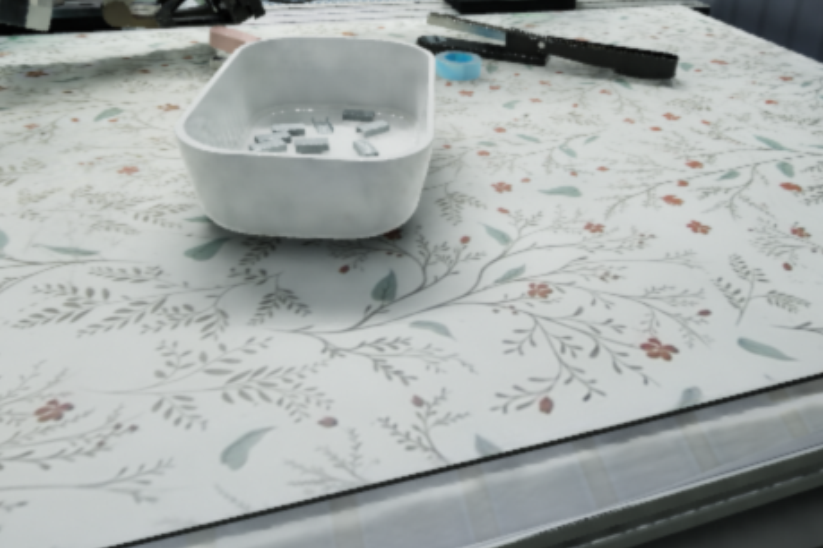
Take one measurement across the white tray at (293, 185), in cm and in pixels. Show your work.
Real span ≈ 15.8 cm
Edge pixels: (175, 137), (433, 137)
Span in pixels = 433 − 175 = 258 px
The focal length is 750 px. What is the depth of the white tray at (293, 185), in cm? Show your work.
Depth = focal length × real span ÷ span in pixels = 750 × 15.8 ÷ 258 = 45.9 cm
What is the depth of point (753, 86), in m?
0.80
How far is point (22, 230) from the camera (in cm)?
47.7
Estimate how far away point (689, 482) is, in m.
0.34
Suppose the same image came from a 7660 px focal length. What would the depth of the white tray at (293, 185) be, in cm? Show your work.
Depth = focal length × real span ÷ span in pixels = 7660 × 15.8 ÷ 258 = 469.1 cm
